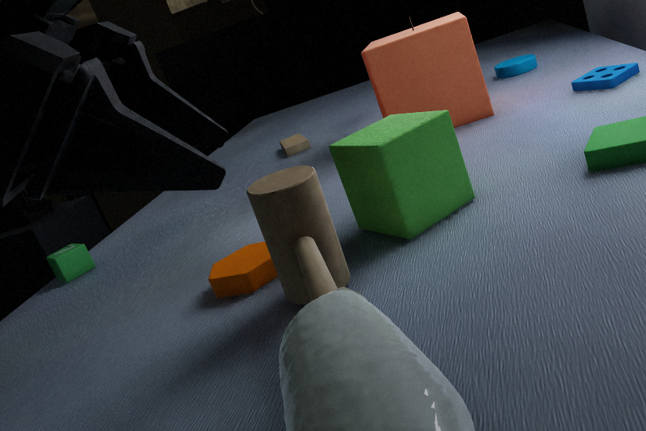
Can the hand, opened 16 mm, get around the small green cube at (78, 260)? nope
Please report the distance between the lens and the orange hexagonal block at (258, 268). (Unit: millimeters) 372 mm
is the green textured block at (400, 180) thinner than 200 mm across yep
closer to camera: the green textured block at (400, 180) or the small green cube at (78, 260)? the green textured block
